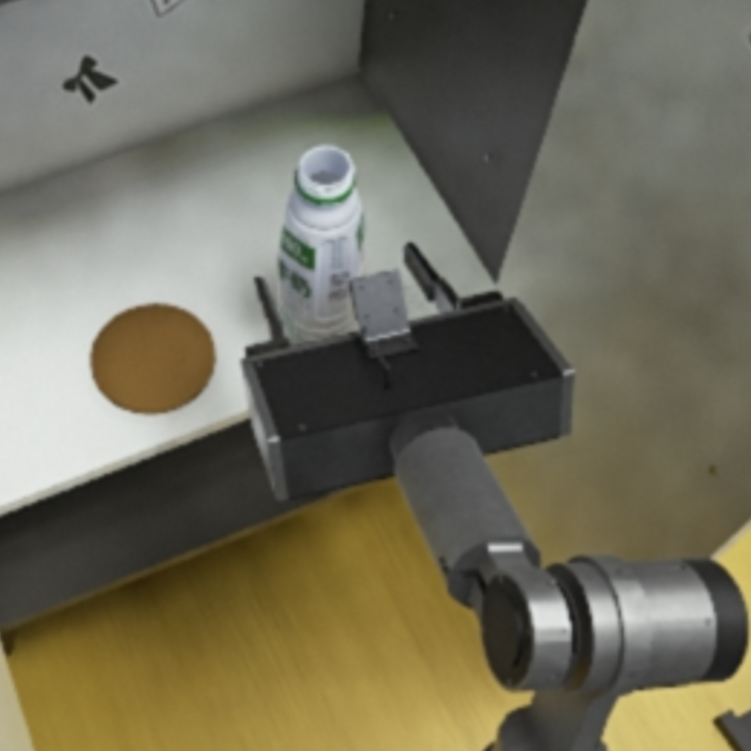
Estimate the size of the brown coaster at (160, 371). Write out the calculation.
Physical span ≈ 9.5 cm
Opposite edges: (92, 374), (213, 344)
Span in the image = √((213 − 92)² + (374 − 344)²) = 125 px
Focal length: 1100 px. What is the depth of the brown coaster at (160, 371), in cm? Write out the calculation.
Distance from the camera = focal length × physical span / span in the image = 1100 × 9.5 / 125 = 83.6 cm
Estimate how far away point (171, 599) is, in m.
1.09
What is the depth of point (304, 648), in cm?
105.6
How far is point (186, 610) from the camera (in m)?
1.08
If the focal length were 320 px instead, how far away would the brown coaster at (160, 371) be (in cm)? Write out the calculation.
Distance from the camera = focal length × physical span / span in the image = 320 × 9.5 / 125 = 24.3 cm
